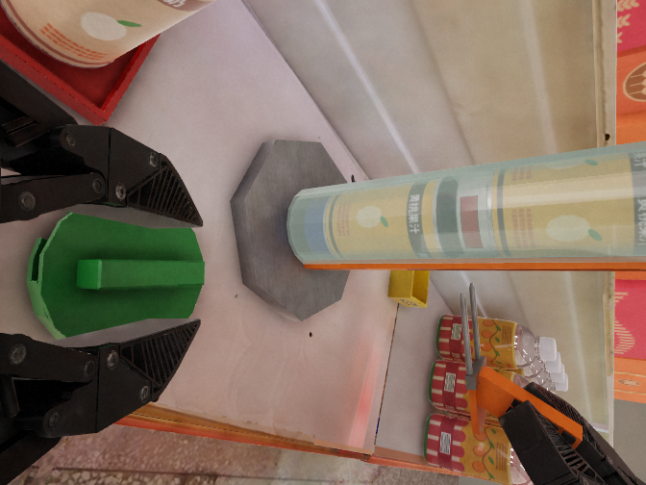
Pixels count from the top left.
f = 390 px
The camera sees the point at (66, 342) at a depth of 13.0 cm.
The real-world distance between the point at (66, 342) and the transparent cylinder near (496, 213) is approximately 22.0 cm.
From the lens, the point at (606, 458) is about 26.5 cm away.
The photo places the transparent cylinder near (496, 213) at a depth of 23.2 cm.
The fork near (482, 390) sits 28.3 cm from the camera.
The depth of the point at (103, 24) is 17.2 cm.
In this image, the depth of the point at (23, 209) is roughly 9.2 cm.
